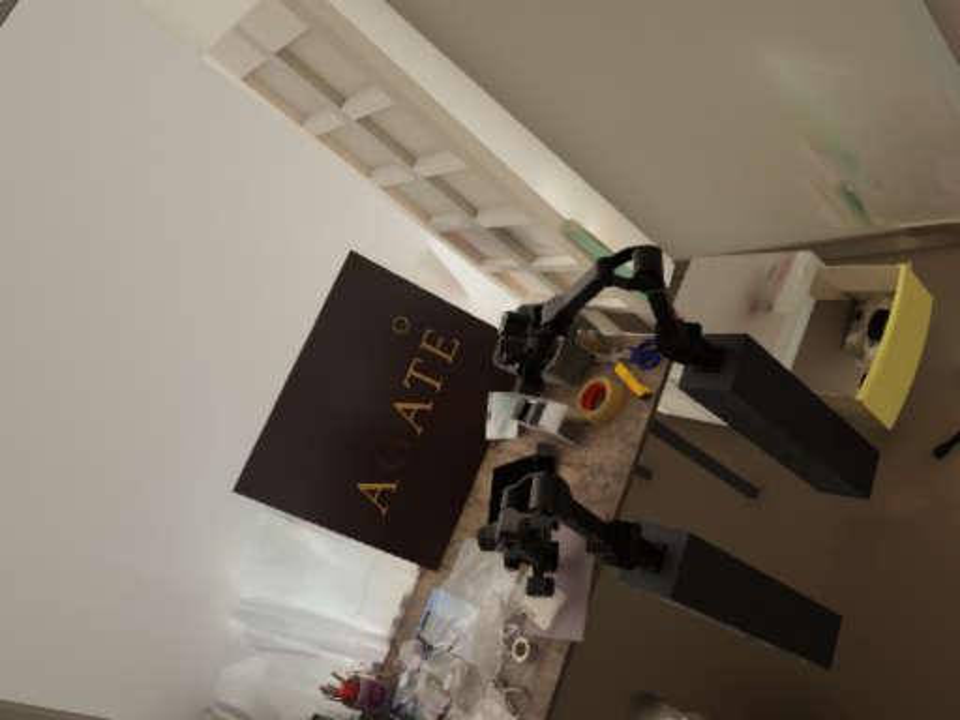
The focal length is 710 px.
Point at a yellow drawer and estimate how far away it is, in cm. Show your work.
Location: (844, 330)
Opposite edges: (806, 325), (922, 351)
Apparent size = √((922 - 806)² + (351 - 325)²) = 119 px
Physical size ≈ 35.0 cm
Depth = focal length · physical size / apparent size = 710 · 35.0 / 119 = 208.8 cm
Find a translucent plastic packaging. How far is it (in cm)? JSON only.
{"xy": [454, 610], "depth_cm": 180.5}
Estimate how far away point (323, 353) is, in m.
1.91
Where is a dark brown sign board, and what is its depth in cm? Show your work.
Location: (368, 428)
Opposite edges: (334, 532), (446, 302)
Apparent size = √((446 - 334)² + (532 - 302)²) = 256 px
Physical size ≈ 70.6 cm
Depth = focal length · physical size / apparent size = 710 · 70.6 / 256 = 195.8 cm
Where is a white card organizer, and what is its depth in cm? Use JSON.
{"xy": [570, 426], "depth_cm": 177.4}
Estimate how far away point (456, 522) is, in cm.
201.3
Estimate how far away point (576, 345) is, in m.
1.86
